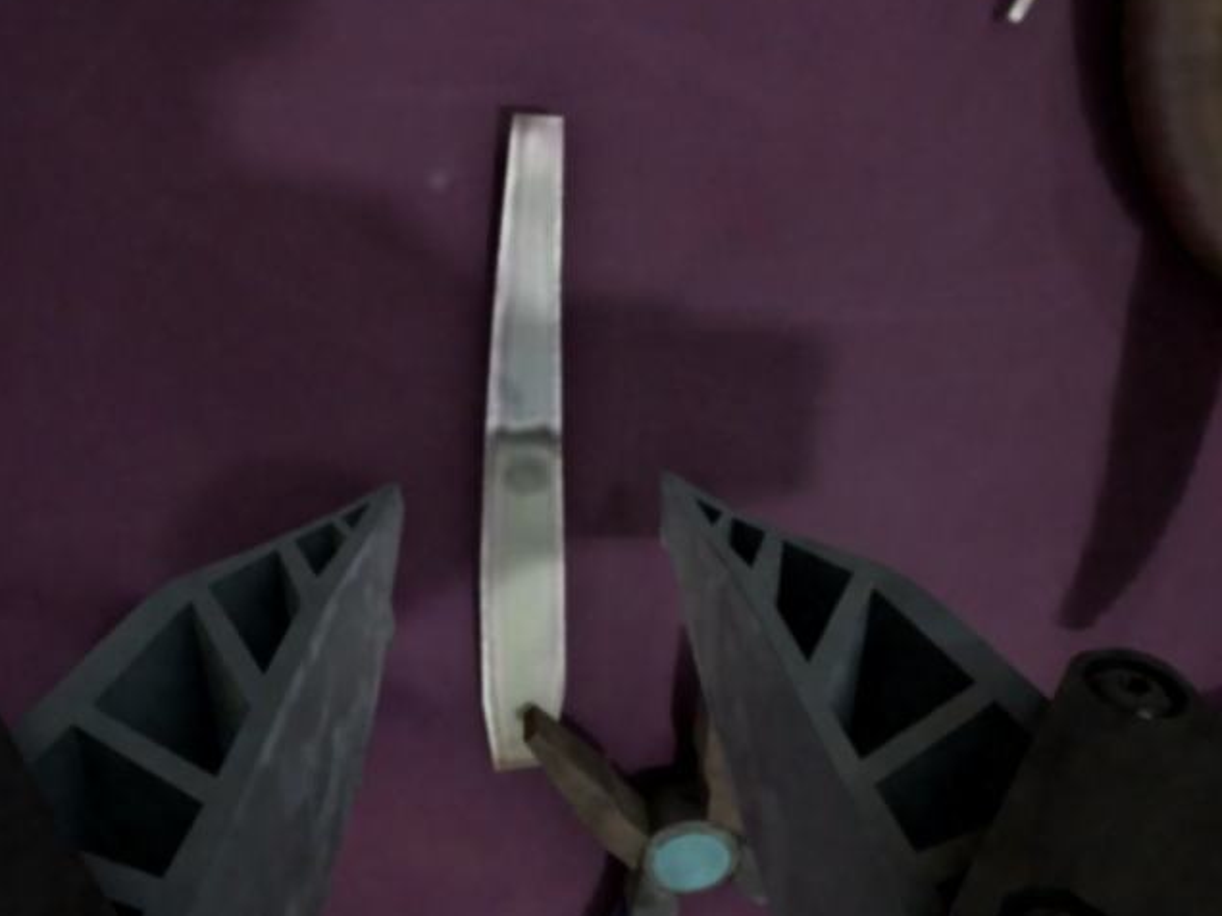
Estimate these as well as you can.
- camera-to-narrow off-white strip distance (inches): 5.6
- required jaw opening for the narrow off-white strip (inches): 0.4
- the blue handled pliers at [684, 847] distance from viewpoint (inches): 5.9
